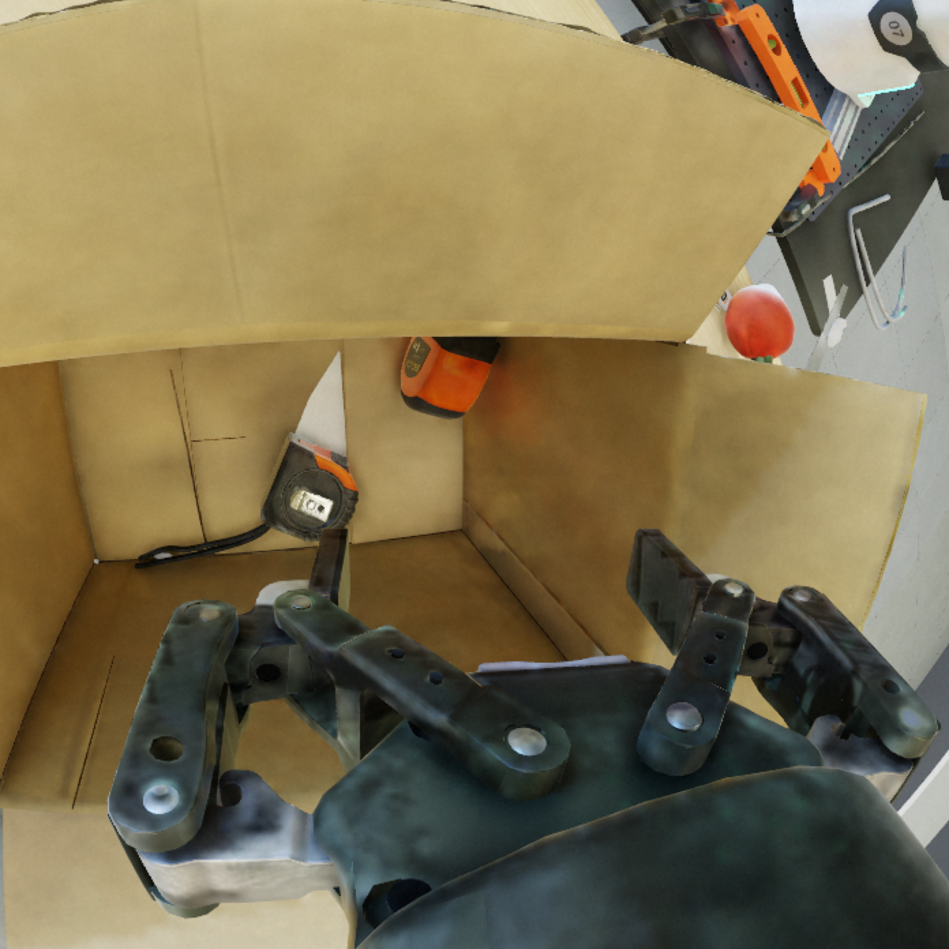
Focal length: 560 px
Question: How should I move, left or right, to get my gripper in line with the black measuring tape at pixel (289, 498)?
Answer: left

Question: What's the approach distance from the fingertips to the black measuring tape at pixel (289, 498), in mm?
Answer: around 235 mm

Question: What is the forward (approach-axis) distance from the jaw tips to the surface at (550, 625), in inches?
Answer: around 5.2 in

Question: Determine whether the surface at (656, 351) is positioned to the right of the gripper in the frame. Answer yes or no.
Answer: yes

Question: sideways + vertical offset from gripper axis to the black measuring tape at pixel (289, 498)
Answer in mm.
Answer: left by 105 mm, down by 80 mm

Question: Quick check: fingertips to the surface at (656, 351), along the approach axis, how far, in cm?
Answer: around 6.0 cm

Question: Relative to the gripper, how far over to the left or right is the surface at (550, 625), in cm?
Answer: right by 7.2 cm

